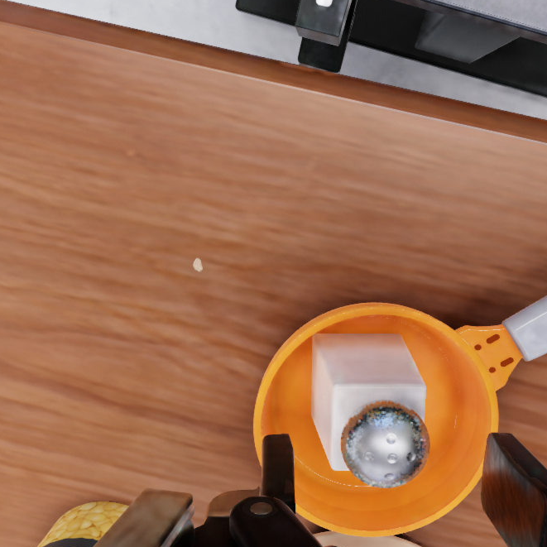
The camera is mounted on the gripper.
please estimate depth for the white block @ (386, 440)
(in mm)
165
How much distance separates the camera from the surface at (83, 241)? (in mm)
248
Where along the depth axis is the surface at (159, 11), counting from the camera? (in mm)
946
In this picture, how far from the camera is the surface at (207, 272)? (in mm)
246
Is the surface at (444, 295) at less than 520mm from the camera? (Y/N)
Y
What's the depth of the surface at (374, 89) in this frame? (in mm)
233
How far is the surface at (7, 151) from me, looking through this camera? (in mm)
242
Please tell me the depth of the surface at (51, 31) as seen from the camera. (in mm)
231
